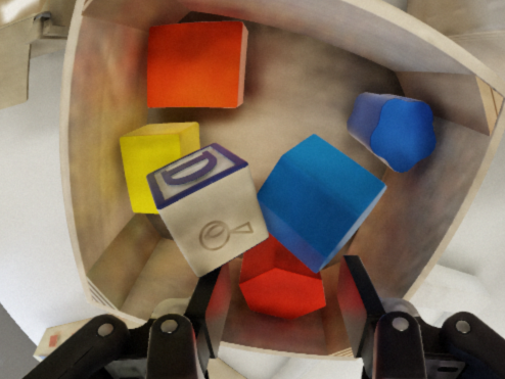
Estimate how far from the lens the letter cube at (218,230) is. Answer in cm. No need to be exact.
8
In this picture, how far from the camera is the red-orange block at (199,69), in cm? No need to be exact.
9
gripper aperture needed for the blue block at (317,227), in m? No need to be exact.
0.03
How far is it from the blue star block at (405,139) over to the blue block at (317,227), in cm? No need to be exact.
5
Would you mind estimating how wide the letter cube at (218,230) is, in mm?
29
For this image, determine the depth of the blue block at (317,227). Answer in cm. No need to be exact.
7
